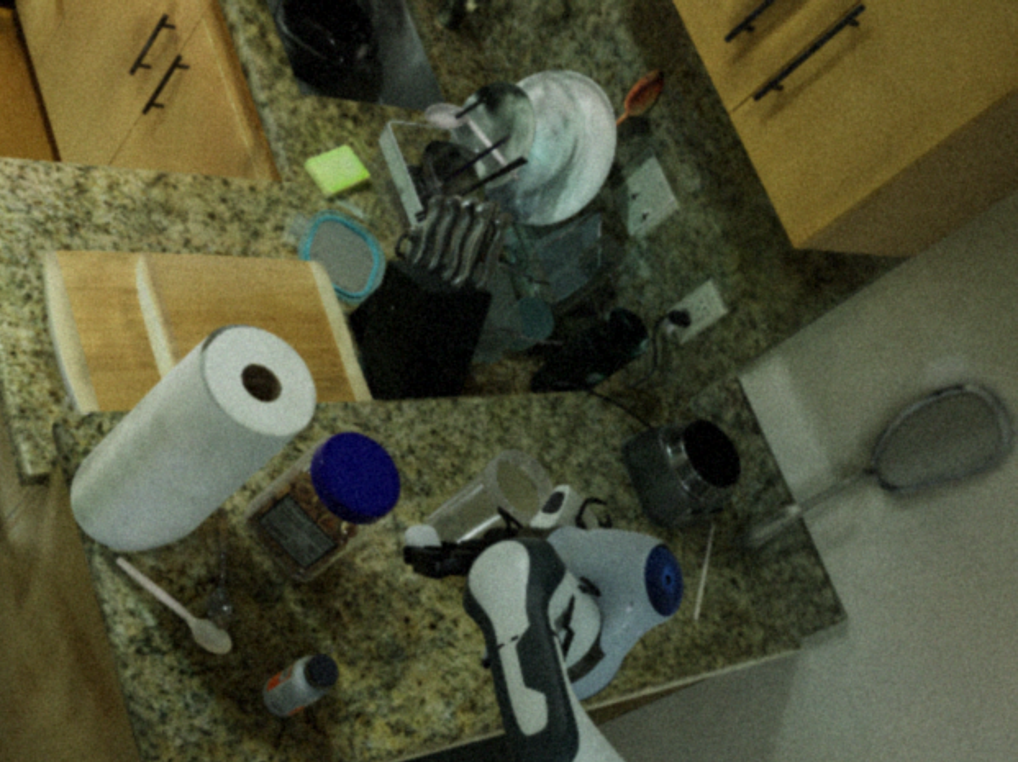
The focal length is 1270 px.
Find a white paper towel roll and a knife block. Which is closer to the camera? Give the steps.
White paper towel roll: pixel (228, 415), depth ≈ 131.0 cm
Knife block: pixel (395, 341), depth ≈ 191.3 cm
Compare the depths: 131.0 < 191.3
Answer: white paper towel roll
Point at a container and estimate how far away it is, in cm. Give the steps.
Location: (307, 526)
Opposite edges: (283, 473), (347, 550)
Size in the image = sqrt((347 - 283)^2 + (550 - 473)^2) = 100 px
Actual size ≈ 12.0 cm
Depth = focal length * actual size / size in the image = 1270 * 12.0 / 100 = 152.4 cm
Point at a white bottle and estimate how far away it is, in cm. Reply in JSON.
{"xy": [284, 687], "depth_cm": 147.4}
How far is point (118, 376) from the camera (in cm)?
171.9
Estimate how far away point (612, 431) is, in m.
2.104
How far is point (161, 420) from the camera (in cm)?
135.8
